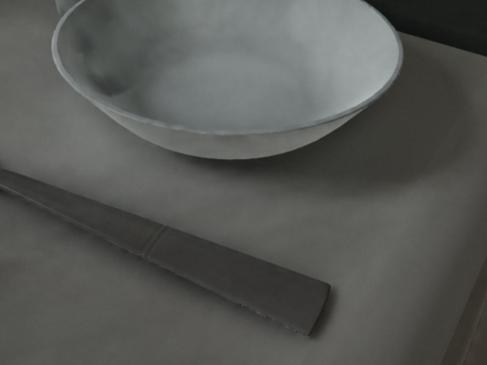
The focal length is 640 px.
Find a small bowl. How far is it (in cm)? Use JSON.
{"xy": [292, 82], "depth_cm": 27.9}
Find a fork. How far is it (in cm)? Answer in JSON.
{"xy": [124, 229], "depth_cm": 19.7}
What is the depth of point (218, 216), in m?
0.215
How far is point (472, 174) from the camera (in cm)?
24.4
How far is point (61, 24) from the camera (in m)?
0.250
